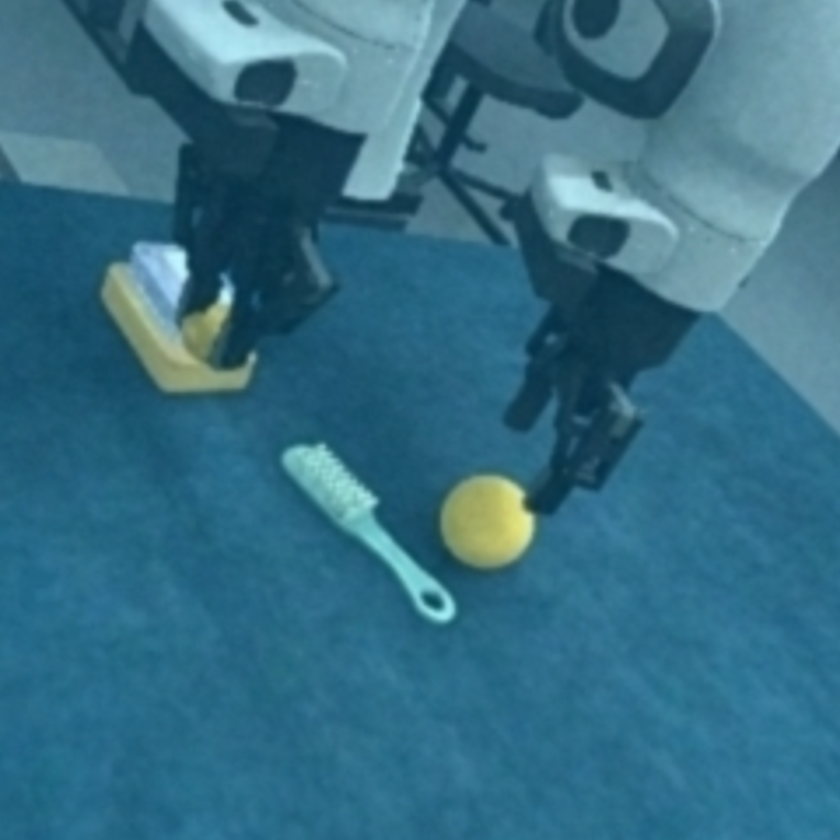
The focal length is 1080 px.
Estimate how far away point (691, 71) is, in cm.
54.7
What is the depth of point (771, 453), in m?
1.14
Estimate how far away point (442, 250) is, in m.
1.12
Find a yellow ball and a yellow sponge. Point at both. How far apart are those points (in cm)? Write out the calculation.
Yellow ball: at (481, 519), depth ≈ 72.7 cm
Yellow sponge: at (173, 362), depth ≈ 73.4 cm
Offset in the image plane ≈ 23.5 cm
Depth offset = 73.4 - 72.7 = 0.7 cm
Total distance = √(offset in the image plane² + depth offset²) = √(23.5² + 0.7²) = 23.5 cm
